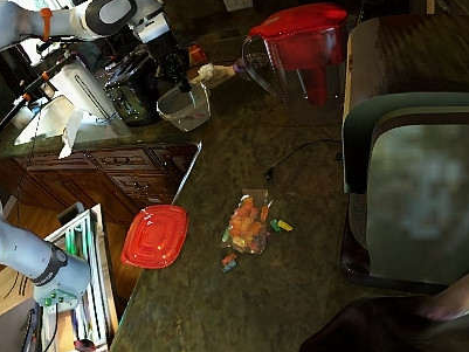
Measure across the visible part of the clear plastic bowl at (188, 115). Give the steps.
Real span ≈ 14.9 cm
Edge pixels: (165, 120), (210, 90)
Span in the image = √((210 − 165)² + (120 − 90)²) = 54 px
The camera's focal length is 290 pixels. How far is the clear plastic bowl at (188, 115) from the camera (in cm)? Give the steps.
Distance = focal length × real span ÷ span in the image = 290 × 14.9 ÷ 54 = 80.0 cm
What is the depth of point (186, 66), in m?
0.672
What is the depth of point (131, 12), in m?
0.477
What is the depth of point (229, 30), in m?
1.108
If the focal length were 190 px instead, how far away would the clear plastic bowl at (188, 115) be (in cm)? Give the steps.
Distance = focal length × real span ÷ span in the image = 190 × 14.9 ÷ 54 = 52.4 cm
